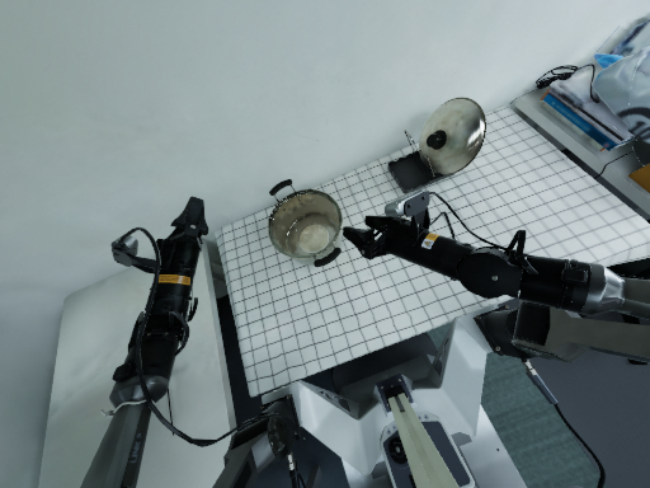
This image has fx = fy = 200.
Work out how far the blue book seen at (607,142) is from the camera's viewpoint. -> The camera sees the blue book seen at (607,142) at a depth of 616 mm.
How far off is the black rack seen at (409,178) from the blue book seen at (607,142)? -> The real-world distance between the blue book seen at (607,142) and the black rack seen at (409,178) is approximately 563 mm.
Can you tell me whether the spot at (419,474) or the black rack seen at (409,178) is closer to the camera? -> Depth-wise, of the spot at (419,474) and the black rack seen at (409,178), the nearer is the spot at (419,474).
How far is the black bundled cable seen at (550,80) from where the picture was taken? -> The camera sees the black bundled cable seen at (550,80) at a depth of 717 mm.
